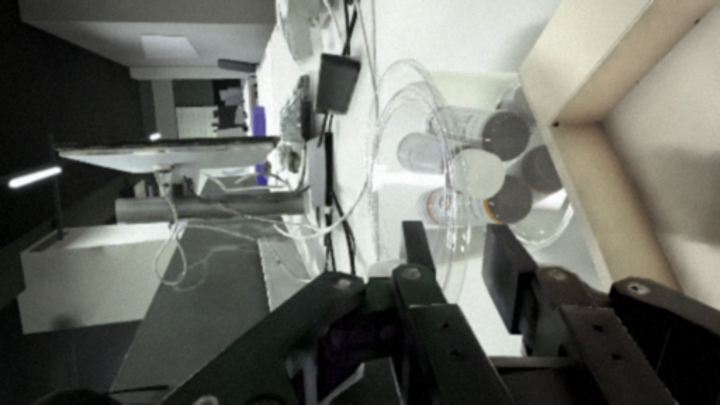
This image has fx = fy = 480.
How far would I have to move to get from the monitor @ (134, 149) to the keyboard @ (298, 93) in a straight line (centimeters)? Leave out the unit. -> 38.3
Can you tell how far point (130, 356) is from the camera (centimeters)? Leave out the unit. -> 92.5
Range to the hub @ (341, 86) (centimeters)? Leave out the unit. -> 63.1
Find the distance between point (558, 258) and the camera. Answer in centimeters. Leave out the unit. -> 24.6
